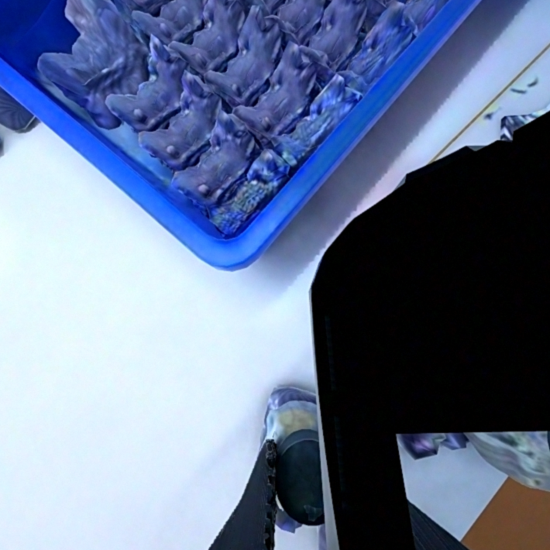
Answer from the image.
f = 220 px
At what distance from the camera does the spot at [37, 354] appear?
~15.4 centimetres
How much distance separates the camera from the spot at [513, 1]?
~19.1 centimetres
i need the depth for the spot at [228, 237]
~14.6 centimetres
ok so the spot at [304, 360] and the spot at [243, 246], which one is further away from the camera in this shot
the spot at [304, 360]
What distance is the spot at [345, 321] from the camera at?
~1.8 centimetres
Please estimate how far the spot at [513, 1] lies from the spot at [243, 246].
~34.1 centimetres
